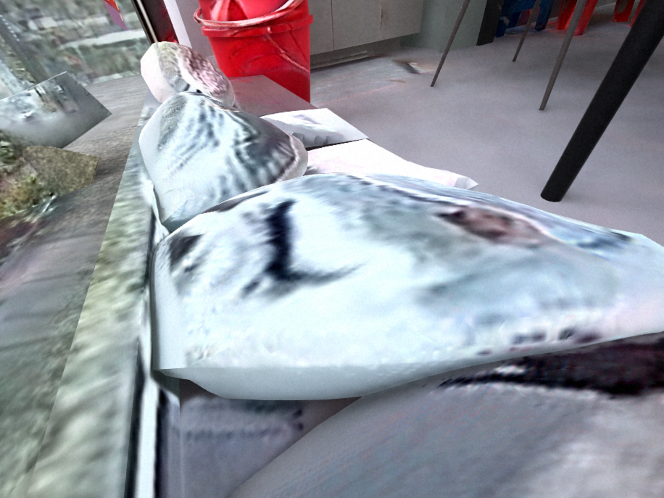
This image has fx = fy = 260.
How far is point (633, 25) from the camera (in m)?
0.32
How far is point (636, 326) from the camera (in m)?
0.08
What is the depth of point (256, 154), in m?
0.21
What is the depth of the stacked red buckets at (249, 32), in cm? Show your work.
True span ≈ 28.3 cm
Edge pixels: (201, 30), (310, 35)
Span in the image = √((310 - 201)² + (35 - 30)²) = 109 px
Depth = focal length × true span / span in the image = 260 × 28.3 / 109 = 67.5 cm
